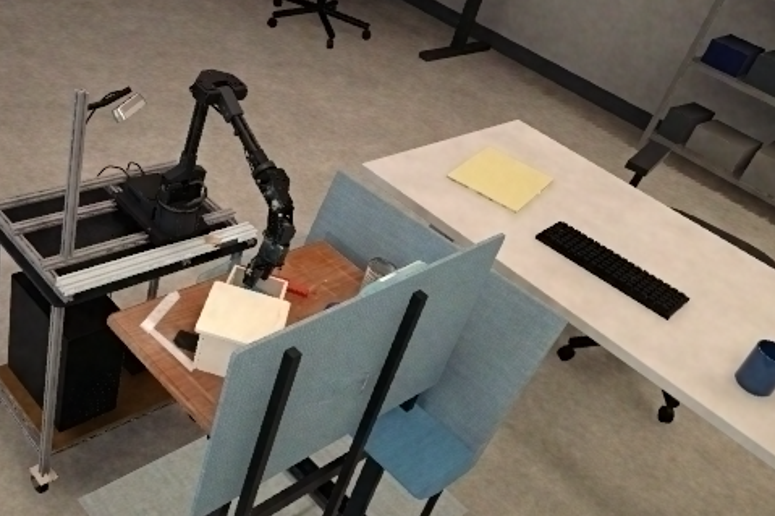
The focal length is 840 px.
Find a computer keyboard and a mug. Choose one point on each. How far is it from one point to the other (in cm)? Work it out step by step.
Computer keyboard: pixel (657, 301), depth ≈ 194.5 cm
Mug: pixel (758, 367), depth ≈ 173.8 cm
Offset in the image plane ≈ 16.9 cm
Depth offset = 194.5 − 173.8 = 20.7 cm
Distance = √(offset in the image plane² + depth offset²) = √(16.9² + 20.7²) = 26.7 cm
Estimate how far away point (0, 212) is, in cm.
181.9
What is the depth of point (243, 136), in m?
1.586
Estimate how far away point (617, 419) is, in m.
2.741
